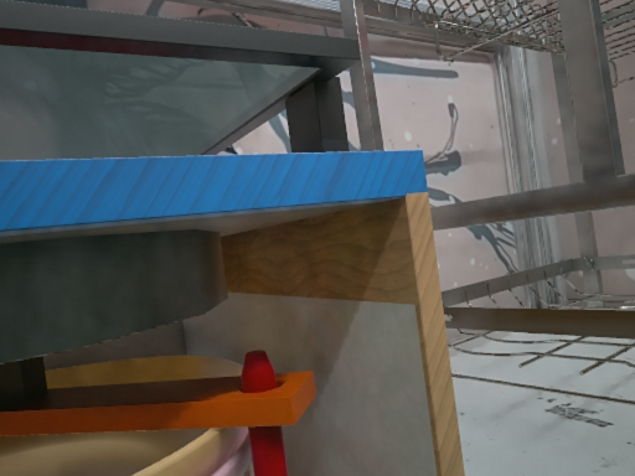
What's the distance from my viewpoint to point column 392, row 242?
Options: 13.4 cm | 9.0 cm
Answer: 13.4 cm
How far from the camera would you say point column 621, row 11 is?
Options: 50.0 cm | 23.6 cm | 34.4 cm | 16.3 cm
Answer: 50.0 cm
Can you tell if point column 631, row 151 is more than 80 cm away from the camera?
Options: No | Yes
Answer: No
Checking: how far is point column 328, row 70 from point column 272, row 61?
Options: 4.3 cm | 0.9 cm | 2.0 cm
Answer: 2.0 cm
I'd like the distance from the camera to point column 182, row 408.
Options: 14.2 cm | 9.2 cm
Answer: 14.2 cm
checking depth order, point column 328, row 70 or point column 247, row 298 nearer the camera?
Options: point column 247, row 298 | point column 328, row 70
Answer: point column 328, row 70
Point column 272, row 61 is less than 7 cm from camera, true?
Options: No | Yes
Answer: No
